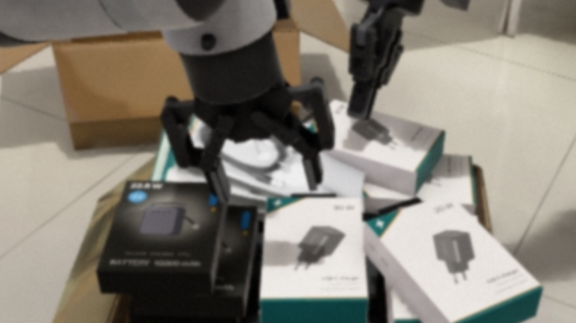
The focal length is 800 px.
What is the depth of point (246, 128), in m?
0.674
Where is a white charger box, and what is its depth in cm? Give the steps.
Position in the image: (312, 242)
Edges: (263, 261), (365, 261)
Size in the image = 365 - 263 = 102 px
Real size ≈ 9.7 cm
Distance = focal length * real size / size in the image = 800 * 9.7 / 102 = 76.1 cm
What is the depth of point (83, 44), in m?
1.136
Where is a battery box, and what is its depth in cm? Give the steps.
Position in the image: (141, 260)
Edges: (107, 236), (221, 240)
Size in the image = sqrt((221 - 107)^2 + (240 - 236)^2) = 114 px
Real size ≈ 10.2 cm
Distance = focal length * real size / size in the image = 800 * 10.2 / 114 = 71.6 cm
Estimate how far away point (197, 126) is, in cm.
89.7
